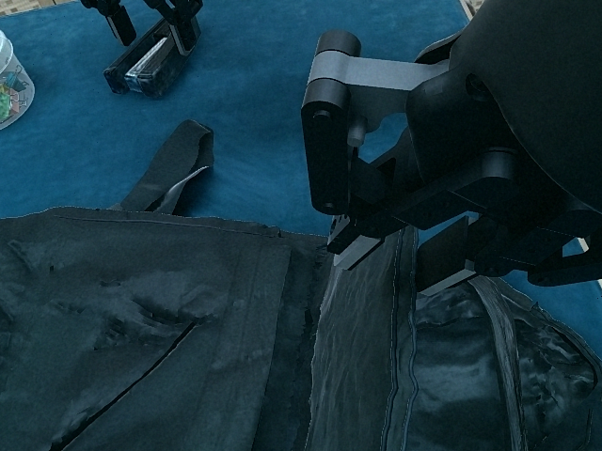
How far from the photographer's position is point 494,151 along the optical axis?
0.151 meters

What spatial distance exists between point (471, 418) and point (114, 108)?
1.513 feet

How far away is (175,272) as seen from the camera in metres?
0.411

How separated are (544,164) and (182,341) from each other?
304 mm

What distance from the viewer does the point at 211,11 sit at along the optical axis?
2.303ft

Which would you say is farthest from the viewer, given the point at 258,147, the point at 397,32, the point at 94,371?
the point at 397,32

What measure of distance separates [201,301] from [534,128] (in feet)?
1.015

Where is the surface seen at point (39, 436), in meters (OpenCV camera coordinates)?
(-0.157, 0.127, 0.362)

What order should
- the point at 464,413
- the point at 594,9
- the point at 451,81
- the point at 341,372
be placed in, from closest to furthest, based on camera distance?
1. the point at 594,9
2. the point at 451,81
3. the point at 341,372
4. the point at 464,413

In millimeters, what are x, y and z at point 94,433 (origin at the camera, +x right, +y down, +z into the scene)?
(-122, 123, 355)

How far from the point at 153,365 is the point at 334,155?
10.32 inches

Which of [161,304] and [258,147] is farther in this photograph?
[258,147]

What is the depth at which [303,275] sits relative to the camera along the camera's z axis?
40.3 cm

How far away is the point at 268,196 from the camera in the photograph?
0.512 m

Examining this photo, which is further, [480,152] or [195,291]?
[195,291]

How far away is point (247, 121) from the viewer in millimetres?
575

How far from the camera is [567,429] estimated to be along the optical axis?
33.3cm

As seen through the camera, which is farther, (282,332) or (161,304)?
(161,304)

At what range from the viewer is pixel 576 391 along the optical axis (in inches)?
14.00

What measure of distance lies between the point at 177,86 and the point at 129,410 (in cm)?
37.0

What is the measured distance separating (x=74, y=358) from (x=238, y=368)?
0.117 m

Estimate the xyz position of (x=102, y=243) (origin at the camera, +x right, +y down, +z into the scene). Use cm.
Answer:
(-14.7, 1.4, 44.5)

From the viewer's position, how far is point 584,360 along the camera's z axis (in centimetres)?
37.4
